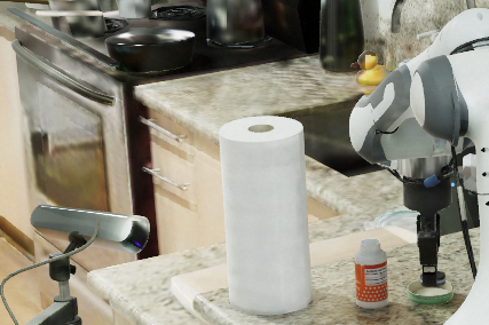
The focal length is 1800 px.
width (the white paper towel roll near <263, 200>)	0.4 ft
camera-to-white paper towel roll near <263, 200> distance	8.9 ft
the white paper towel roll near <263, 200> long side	1.0 ft
